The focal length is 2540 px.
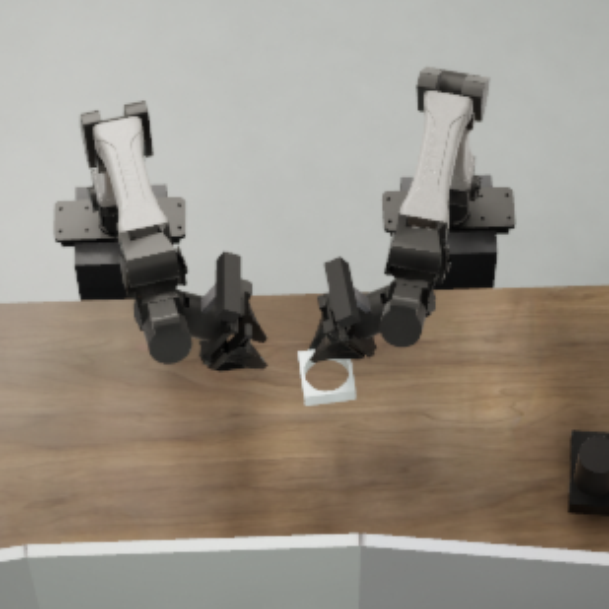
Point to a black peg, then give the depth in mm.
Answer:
(594, 489), 3502 mm

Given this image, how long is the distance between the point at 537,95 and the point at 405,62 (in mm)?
259

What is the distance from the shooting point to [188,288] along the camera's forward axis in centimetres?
458.3

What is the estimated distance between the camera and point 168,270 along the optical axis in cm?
329.7

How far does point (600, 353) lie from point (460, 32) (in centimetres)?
134.0

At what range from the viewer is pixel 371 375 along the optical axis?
365.1 centimetres

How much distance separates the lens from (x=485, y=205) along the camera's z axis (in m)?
3.857

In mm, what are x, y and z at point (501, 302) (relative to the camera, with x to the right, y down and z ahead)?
(288, -3, 3709)

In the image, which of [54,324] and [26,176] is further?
[26,176]

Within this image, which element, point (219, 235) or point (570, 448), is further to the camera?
point (219, 235)

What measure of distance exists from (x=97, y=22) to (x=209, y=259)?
0.576 meters

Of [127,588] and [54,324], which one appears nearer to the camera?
[127,588]

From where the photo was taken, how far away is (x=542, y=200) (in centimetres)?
467.1

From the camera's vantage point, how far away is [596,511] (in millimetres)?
3527

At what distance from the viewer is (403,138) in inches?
186.64

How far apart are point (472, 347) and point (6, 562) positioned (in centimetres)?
91.8

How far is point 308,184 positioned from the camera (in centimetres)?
469.2

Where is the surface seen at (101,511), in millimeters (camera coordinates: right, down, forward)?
(-284, 290, 3546)
